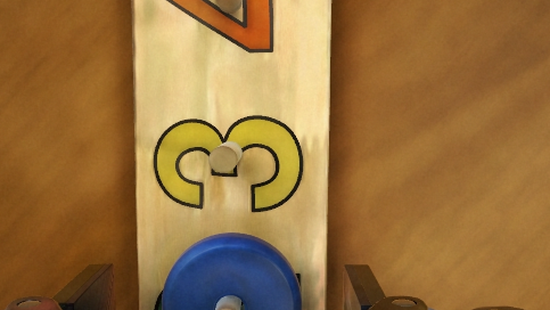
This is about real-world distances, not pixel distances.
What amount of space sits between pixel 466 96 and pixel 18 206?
5.38 inches

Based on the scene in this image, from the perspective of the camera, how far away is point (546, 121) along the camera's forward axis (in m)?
0.197

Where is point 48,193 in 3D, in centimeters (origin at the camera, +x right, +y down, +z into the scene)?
(-6.8, 1.1, 19.9)

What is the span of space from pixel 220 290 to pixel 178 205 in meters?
0.027

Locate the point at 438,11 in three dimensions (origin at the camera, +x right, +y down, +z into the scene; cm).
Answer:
(4.7, -4.1, 19.4)

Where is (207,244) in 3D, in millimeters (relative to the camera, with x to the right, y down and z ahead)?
(-18, 24, 179)

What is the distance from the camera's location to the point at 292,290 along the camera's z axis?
0.587ft

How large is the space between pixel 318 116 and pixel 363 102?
0.019m

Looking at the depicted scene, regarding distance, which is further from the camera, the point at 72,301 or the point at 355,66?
the point at 355,66

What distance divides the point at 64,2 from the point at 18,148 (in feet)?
0.147

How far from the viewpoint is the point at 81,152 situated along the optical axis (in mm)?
198

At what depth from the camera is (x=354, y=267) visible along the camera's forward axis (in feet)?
0.590

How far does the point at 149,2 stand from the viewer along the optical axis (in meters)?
0.182

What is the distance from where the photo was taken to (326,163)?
186 mm

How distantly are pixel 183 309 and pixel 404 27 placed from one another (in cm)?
10.1

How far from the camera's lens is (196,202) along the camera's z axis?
0.615ft

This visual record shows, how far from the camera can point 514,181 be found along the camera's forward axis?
199mm

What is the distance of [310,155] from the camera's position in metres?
0.186

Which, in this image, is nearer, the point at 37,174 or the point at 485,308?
the point at 485,308

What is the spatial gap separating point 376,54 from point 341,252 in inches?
2.35
